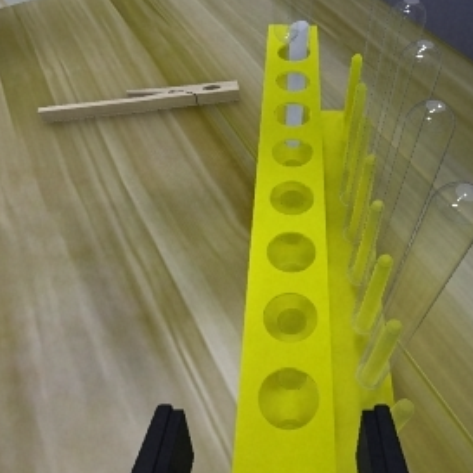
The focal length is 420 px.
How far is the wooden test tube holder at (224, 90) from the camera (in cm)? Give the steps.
True size: about 17.4 cm
Opposite edges: (38, 111), (238, 89)
Apparent size = sqrt((238 - 38)^2 + (111 - 89)^2) = 201 px
Depth = focal length * true size / apparent size = 420 * 17.4 / 201 = 36.4 cm
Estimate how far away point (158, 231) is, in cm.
30.2
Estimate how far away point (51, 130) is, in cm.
36.4
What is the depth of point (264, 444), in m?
0.140
